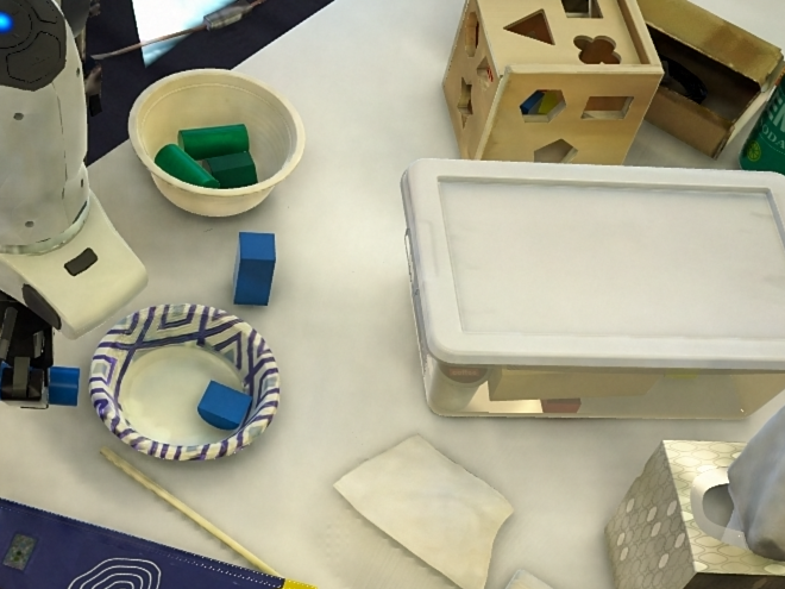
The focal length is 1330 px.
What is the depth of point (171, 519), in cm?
102.2
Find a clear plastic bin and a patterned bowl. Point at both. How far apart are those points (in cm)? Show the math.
Clear plastic bin: pixel (739, 384), depth ≈ 107.3 cm
Patterned bowl: pixel (157, 362), depth ≈ 109.5 cm
Difference in the image plane ≈ 47.0 cm
Depth difference = 109.5 - 107.3 = 2.2 cm
Distance = √(difference in the image plane² + depth difference²) = √(47.0² + 2.2²) = 47.1 cm
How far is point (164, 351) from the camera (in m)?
1.097
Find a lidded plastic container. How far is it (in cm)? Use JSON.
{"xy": [578, 300], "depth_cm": 103.1}
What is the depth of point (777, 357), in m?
1.015
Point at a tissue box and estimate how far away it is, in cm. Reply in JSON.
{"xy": [688, 532], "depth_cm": 91.4}
